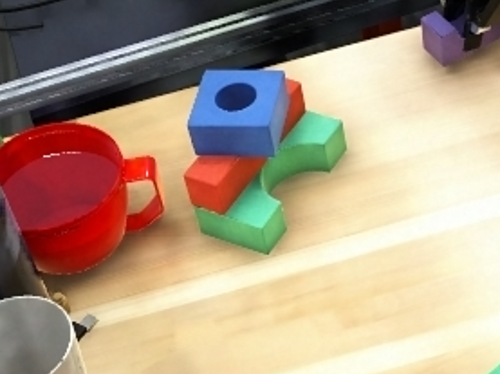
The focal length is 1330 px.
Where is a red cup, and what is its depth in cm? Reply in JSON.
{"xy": [83, 214], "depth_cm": 121.9}
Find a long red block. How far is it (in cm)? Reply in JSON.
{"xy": [226, 183], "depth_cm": 119.0}
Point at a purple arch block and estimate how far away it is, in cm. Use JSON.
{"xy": [434, 31], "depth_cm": 131.3}
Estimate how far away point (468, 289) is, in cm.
115.2
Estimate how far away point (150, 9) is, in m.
1.58
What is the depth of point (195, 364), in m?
1.15
